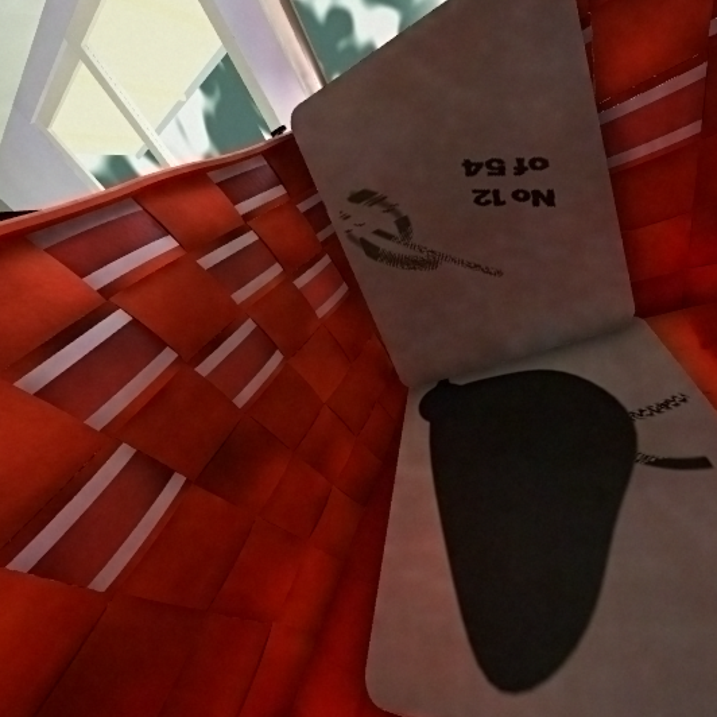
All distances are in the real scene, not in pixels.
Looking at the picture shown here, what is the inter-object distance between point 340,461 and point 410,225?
0.205 feet

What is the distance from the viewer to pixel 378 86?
70mm

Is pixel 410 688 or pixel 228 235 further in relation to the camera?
pixel 228 235

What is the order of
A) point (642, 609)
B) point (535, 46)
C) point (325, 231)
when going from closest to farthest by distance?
point (642, 609) < point (535, 46) < point (325, 231)

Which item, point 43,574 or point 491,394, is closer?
point 43,574

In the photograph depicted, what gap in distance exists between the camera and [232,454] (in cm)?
6.4

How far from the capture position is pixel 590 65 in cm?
6.3

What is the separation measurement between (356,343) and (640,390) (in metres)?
0.068

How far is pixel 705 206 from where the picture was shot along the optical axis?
6.8 centimetres

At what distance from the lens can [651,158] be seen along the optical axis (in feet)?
0.217

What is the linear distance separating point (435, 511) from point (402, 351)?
43 millimetres

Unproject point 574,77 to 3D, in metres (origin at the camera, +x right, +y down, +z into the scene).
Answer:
(0.042, -0.054, 0.060)

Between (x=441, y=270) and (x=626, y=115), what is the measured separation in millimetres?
48

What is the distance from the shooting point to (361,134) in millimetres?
74

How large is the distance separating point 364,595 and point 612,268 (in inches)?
3.57

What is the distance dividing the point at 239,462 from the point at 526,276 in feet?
0.249

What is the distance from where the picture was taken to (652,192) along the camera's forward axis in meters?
0.069

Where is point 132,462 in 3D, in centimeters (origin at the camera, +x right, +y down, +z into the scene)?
(-3.4, 1.6, 5.2)

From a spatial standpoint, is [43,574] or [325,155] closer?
[43,574]

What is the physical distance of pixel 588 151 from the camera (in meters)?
0.063

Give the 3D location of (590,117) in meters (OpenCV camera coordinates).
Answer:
(0.047, -0.048, 0.061)

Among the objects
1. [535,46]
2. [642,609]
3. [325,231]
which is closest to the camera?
[642,609]

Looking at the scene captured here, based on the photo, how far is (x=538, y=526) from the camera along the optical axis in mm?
52
